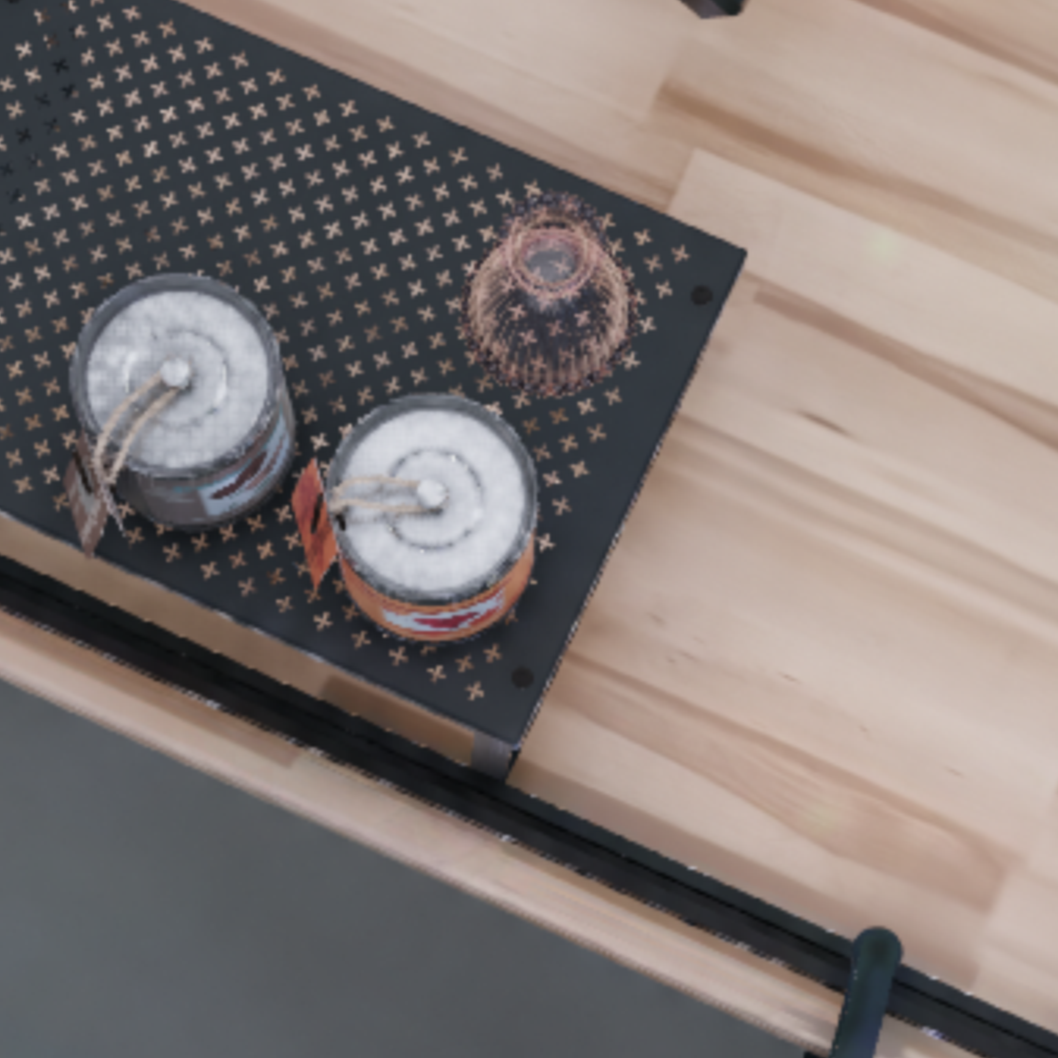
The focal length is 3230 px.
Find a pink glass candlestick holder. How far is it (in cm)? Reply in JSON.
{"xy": [541, 315], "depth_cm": 121.6}
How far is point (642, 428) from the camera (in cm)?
125.6
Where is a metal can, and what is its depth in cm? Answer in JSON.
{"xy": [491, 594], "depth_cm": 117.6}
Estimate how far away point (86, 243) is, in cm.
127.6
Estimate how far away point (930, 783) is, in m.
1.36
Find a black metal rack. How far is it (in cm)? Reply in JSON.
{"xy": [626, 422], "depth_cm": 125.7}
